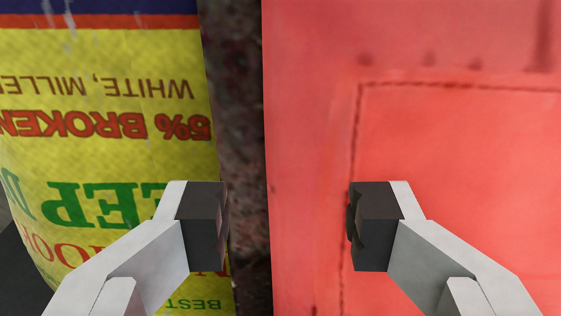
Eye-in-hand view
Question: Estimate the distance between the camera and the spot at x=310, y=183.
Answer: approximately 121 millimetres

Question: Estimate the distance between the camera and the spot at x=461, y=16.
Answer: approximately 95 millimetres

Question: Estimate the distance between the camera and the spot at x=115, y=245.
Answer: approximately 76 millimetres

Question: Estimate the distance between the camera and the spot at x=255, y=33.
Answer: approximately 105 millimetres

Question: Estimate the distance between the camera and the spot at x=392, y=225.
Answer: approximately 85 millimetres

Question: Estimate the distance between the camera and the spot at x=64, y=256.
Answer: approximately 200 millimetres

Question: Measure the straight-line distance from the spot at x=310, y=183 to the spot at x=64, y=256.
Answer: approximately 155 millimetres

